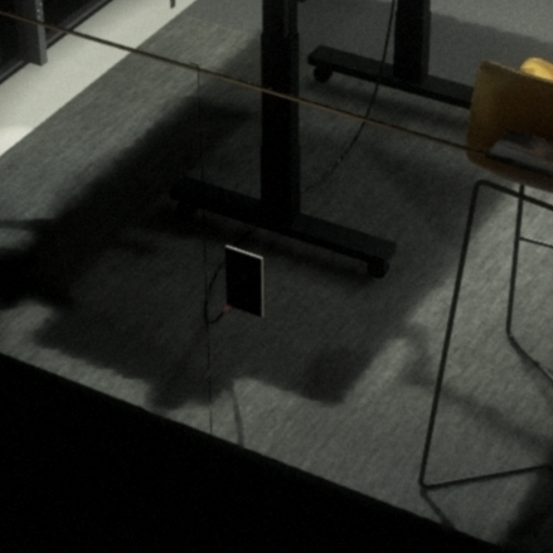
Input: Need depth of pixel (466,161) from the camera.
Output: 4.79 m
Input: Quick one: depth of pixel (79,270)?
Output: 4.43 m
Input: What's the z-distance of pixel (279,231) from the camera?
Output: 4.44 m
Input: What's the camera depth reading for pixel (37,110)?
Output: 5.00 m
